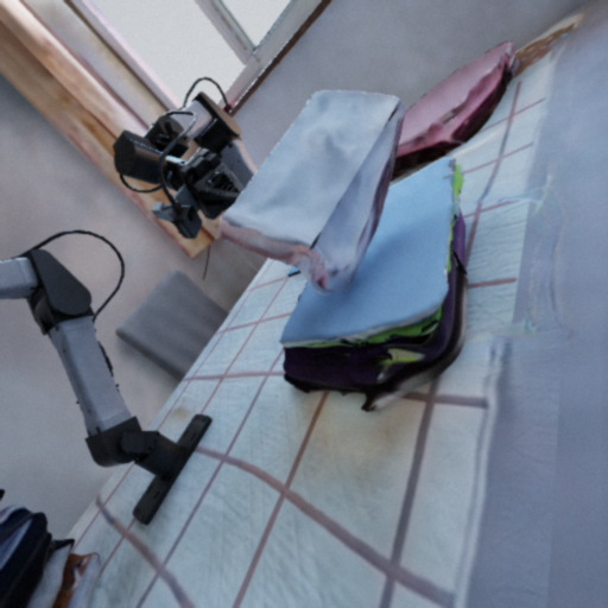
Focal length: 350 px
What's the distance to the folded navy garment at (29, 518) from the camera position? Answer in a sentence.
From where the picture was taken, the folded navy garment at (29, 518) is about 21.3 inches away.
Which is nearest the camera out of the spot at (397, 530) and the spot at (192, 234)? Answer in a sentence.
Measured from the camera, the closer of the spot at (397, 530) and the spot at (192, 234) is the spot at (397, 530).
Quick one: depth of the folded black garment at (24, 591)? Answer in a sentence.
Seen from the camera, the folded black garment at (24, 591) lies at a depth of 19.5 inches.
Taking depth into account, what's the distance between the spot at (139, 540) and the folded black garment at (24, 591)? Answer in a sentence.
The spot at (139, 540) and the folded black garment at (24, 591) are 5.9 inches apart.
